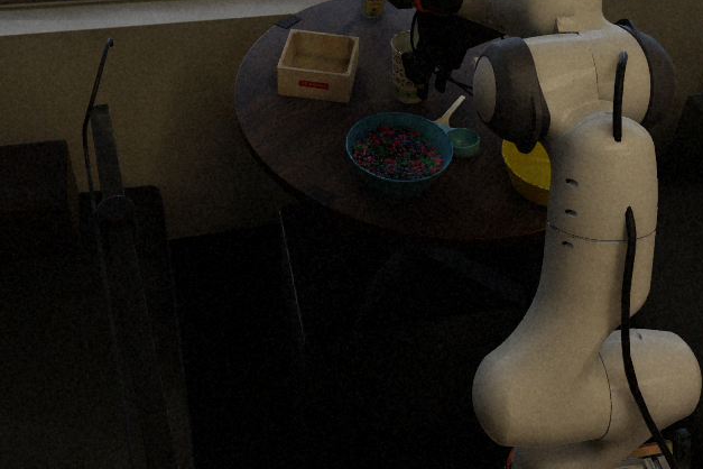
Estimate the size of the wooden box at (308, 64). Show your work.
Actual span ≈ 14.3 cm
Opposite edges: (279, 61), (356, 70)
Span in pixels = sqrt((356 - 279)^2 + (70 - 61)^2) = 78 px
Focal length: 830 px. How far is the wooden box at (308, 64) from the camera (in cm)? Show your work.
Depth = focal length * actual span / span in pixels = 830 * 14.3 / 78 = 152.2 cm
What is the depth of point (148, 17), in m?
2.04
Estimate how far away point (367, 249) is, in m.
1.55
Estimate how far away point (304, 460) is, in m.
1.96
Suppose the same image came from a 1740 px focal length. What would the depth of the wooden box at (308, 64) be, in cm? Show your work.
Depth = focal length * actual span / span in pixels = 1740 * 14.3 / 78 = 319.0 cm
